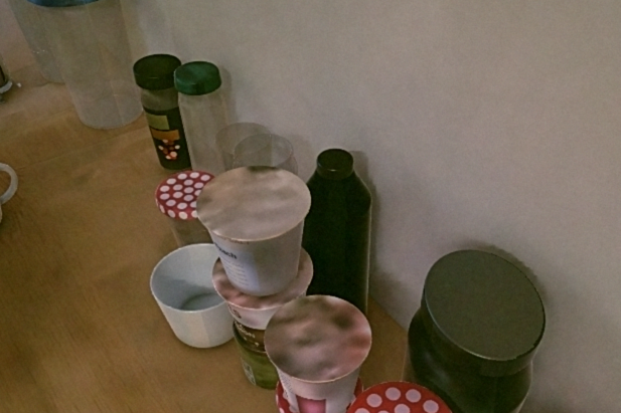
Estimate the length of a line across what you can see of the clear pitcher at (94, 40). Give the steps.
Actual size ≈ 11.3 cm
Opposite edges: (50, 48), (127, 35)
Size in pixels = √((127 - 50)² + (48 - 35)²) = 78 px
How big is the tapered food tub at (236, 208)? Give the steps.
Actual size ≈ 10.8 cm
Opposite edges: (236, 168), (292, 282)
Size in pixels = √((292 - 236)² + (282 - 168)²) = 127 px
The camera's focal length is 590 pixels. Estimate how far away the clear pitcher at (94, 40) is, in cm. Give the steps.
Depth = focal length × actual size / size in pixels = 590 × 11.3 / 78 = 85.5 cm
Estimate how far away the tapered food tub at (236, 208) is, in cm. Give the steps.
Depth = focal length × actual size / size in pixels = 590 × 10.8 / 127 = 50.2 cm
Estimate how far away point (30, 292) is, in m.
0.721
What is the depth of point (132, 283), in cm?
73.1
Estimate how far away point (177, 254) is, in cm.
66.4
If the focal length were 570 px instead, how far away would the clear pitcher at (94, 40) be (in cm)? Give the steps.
Depth = focal length × actual size / size in pixels = 570 × 11.3 / 78 = 82.6 cm
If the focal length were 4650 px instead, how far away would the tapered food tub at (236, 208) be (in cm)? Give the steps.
Depth = focal length × actual size / size in pixels = 4650 × 10.8 / 127 = 395.4 cm
